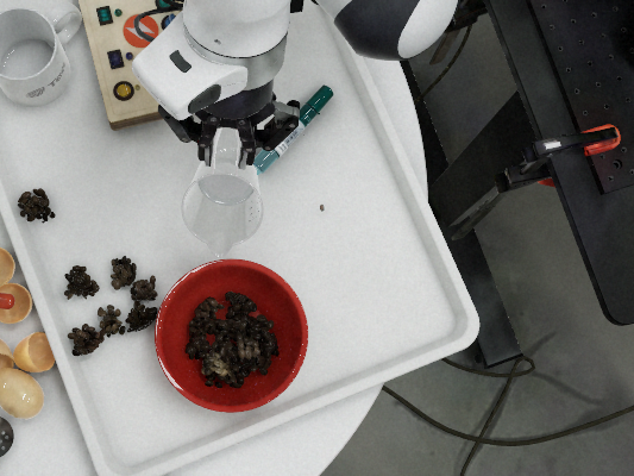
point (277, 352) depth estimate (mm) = 1128
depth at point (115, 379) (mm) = 1122
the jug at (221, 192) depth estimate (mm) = 1120
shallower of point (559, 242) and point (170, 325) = point (170, 325)
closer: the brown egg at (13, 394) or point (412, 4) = point (412, 4)
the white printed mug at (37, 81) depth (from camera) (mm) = 1092
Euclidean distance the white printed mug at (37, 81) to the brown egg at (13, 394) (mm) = 334
